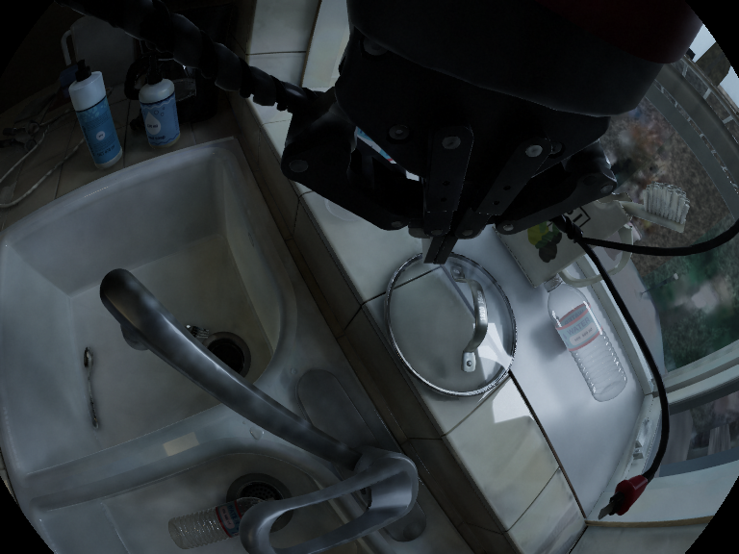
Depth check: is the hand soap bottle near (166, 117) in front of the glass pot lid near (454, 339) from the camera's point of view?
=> No.
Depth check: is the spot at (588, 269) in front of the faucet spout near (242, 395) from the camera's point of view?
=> No.
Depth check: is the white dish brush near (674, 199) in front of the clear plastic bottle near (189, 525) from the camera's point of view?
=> Yes.
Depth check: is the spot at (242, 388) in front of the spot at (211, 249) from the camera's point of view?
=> Yes.
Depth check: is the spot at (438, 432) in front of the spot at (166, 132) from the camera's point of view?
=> Yes.
